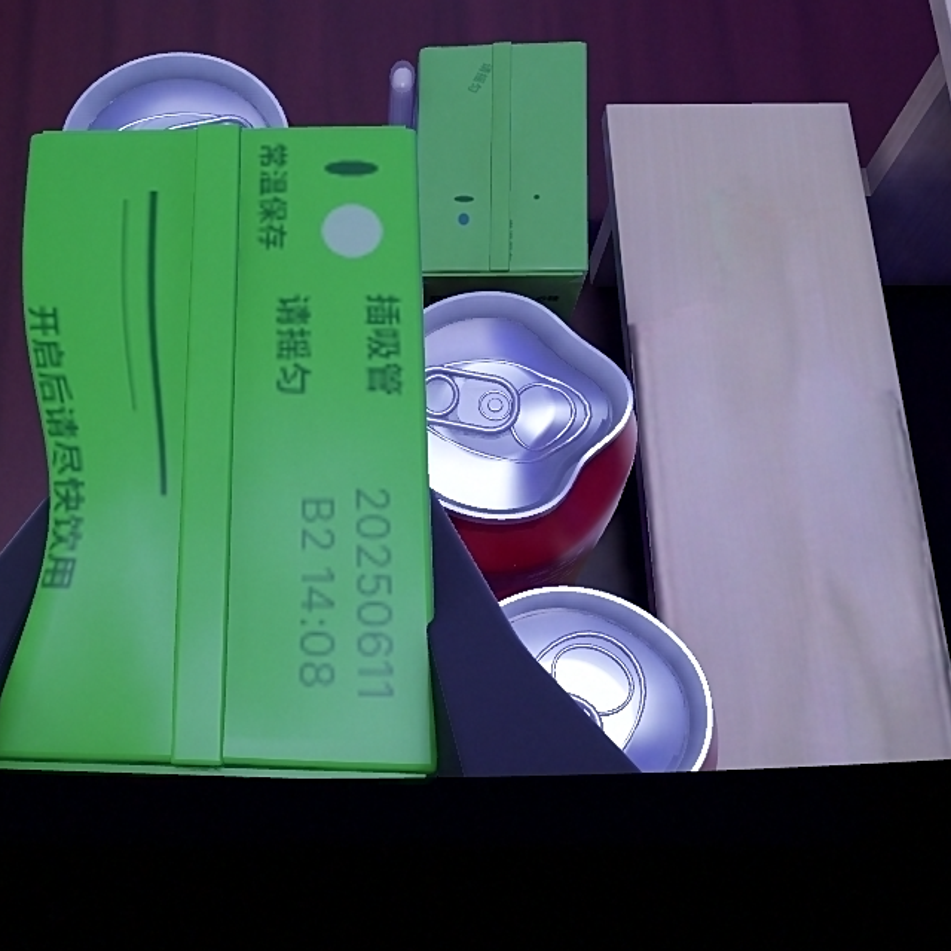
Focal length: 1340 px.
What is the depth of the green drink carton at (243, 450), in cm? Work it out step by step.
True size ≈ 3.4 cm
Endpoints: (46, 450), (427, 450)
Size in the image = 427 − 46 = 381 px
Distance = focal length × true size / size in the image = 1340 × 3.4 / 381 = 12.0 cm
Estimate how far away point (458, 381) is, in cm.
29.3
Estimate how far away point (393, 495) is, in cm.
11.8
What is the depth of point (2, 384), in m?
0.42
